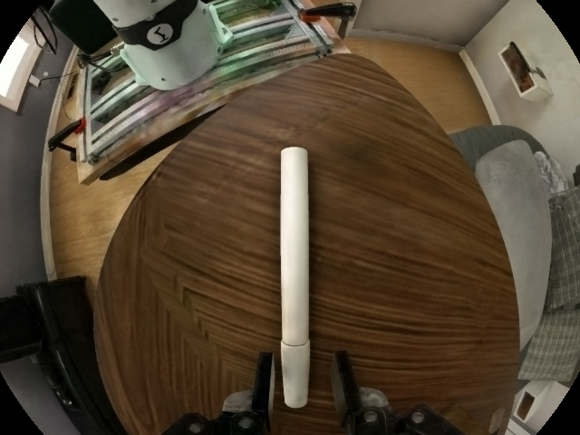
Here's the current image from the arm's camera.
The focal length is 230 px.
the depth at the white marker at (289,203) (cm)? -> The white marker at (289,203) sits about 10.9 cm away.
Tell me the distance between the spot at (351,24) and the white marker at (289,203). In cm, please. -> roughly 156.2 cm
Find the depth of the spot at (188,71). In cm, please. -> 26.5 cm, roughly.
How far back from the lens is the spot at (351,24) (cm)? -> It's roughly 101.9 cm from the lens.
Distance of the spot at (297,265) from the lens (cm)? -> Around 10.6 cm.
Estimate depth: the spot at (397,53). In cm, please. -> The spot at (397,53) sits about 116.0 cm away.
What depth does the camera see the spot at (212,397) at (cm)? -> Maybe 11.2 cm.
Depth of the spot at (280,37) from the viewer (cm)? -> Estimated at 33.2 cm.
